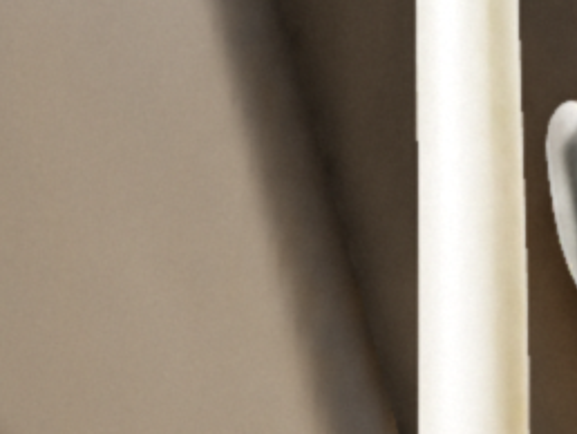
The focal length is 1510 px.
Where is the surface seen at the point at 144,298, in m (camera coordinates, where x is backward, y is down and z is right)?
(-0.259, 0.014, -0.024)

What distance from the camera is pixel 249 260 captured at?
0.987 ft

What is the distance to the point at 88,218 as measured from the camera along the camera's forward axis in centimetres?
25.5

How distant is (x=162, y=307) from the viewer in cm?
26.3

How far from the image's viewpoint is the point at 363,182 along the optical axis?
1.159 feet

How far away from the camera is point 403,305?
0.336 metres

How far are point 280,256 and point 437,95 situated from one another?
0.815ft

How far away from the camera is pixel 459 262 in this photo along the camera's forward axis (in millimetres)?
64

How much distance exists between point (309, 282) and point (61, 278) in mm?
91

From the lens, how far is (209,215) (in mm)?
295

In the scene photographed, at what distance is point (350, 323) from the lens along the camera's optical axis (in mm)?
330

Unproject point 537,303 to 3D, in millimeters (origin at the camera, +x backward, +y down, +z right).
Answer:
(-319, 18, 53)

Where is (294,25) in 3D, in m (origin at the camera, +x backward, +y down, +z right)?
(-0.380, -0.047, 0.002)

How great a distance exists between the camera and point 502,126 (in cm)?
6.6
